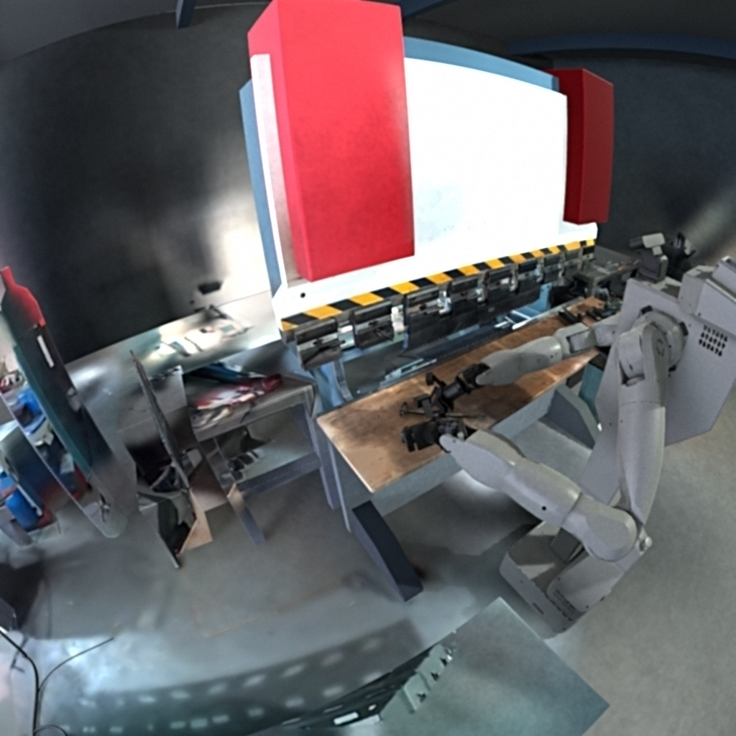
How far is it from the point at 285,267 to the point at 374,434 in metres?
0.619

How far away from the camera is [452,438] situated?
0.791m

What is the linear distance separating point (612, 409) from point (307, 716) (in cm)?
136.4

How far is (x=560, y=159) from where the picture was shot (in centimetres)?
144.0

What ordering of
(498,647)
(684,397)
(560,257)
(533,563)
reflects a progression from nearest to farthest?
(684,397) < (498,647) < (533,563) < (560,257)

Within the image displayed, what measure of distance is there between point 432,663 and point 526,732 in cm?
41.1

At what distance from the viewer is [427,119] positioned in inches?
40.78

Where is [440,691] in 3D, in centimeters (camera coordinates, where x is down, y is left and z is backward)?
(102.1, -22.8, -83.5)

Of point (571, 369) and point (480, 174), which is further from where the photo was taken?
point (571, 369)

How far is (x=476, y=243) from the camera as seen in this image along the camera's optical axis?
1.402 metres

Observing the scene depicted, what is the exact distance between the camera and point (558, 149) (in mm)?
1402

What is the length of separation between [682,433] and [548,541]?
982mm

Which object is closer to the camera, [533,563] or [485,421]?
[485,421]

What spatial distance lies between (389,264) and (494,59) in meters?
1.012

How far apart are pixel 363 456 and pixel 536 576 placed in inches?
39.96

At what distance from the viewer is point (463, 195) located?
1.258m

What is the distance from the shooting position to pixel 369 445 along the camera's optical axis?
119.7 cm

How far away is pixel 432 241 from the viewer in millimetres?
1284

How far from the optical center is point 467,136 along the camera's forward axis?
1.140m

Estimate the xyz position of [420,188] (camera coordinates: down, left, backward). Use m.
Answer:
(-0.614, -0.179, -1.154)

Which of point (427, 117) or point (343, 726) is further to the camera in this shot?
point (427, 117)

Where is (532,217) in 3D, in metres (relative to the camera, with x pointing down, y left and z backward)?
(-0.703, -0.767, -1.509)

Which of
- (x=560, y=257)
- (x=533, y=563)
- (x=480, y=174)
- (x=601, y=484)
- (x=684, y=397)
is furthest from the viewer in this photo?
(x=560, y=257)
